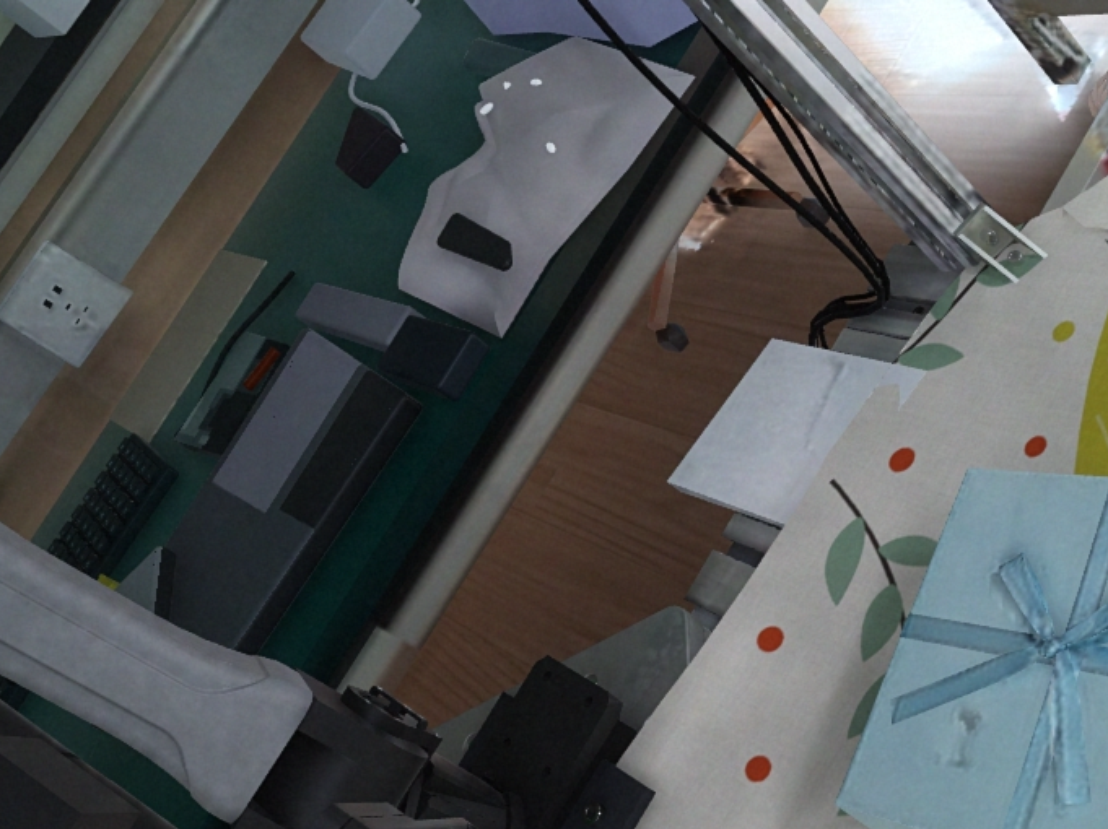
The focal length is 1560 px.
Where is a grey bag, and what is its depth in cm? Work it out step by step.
Pixel: (558, 122)
Opposite edges: (424, 300), (612, 48)
Span in pixels = √((612 − 424)² + (300 − 48)²) = 314 px
Physical span ≈ 23.7 cm
Distance = focal length × physical span / span in pixels = 1560 × 23.7 / 314 = 117.7 cm
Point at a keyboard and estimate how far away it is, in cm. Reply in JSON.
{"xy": [104, 546], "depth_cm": 135.7}
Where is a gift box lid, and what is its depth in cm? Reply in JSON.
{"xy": [1102, 729], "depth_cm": 53.7}
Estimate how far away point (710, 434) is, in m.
0.874
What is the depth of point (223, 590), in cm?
114.8
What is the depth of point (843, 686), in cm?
72.0
